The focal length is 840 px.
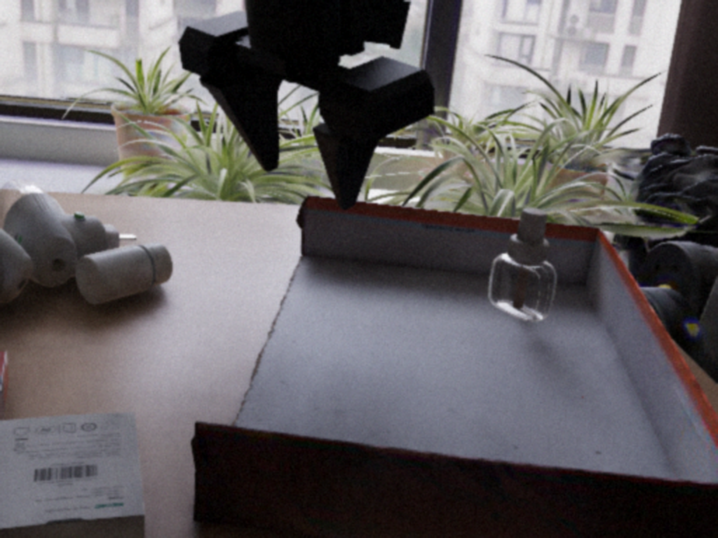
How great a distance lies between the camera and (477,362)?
0.521m

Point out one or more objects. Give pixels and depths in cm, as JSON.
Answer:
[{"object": "white pill bottle", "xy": [125, 278], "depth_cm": 55.1}, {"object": "clear refill bottle", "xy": [522, 294], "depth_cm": 57.2}]

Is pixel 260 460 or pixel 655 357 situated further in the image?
pixel 655 357

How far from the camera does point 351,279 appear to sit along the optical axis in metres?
0.630

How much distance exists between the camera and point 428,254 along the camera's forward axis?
659 millimetres

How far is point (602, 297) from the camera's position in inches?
23.80

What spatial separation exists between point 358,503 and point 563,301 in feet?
1.056

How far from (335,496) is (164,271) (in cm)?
27.4

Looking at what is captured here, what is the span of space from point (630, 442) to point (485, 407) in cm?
7.8

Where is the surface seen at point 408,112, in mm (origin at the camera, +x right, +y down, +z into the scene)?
(28, -89, 480)

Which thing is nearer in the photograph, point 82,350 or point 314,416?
point 314,416

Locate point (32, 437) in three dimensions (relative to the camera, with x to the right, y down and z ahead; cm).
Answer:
(-14.1, 7.3, 36.3)

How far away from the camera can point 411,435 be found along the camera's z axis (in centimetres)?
43.6

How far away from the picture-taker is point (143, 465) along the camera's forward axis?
15.56 inches

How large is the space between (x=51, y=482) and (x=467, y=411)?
0.224 metres

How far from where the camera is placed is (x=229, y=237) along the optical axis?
0.700 meters

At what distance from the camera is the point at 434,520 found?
1.153 ft

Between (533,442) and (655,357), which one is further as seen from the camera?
(655,357)
